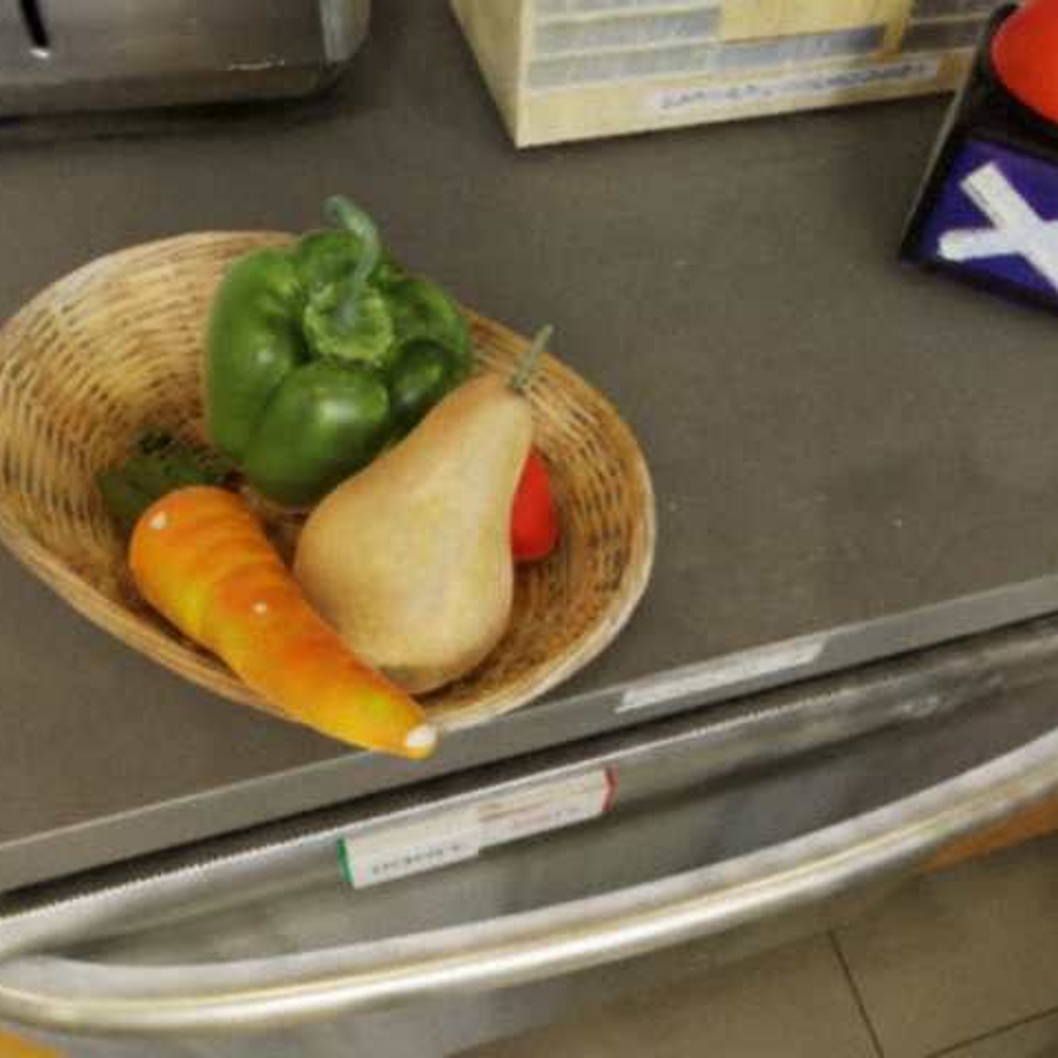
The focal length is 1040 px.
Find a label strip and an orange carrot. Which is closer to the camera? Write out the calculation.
Label strip: pixel (382, 862), depth: about 36.6 cm
Orange carrot: pixel (236, 571), depth: about 27.7 cm
Depths: 27.7 < 36.6
Closer: orange carrot
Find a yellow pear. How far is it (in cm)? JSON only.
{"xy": [419, 613], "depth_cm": 28.0}
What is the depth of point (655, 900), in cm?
38.8
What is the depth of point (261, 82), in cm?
46.7
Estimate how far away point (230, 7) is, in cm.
43.5
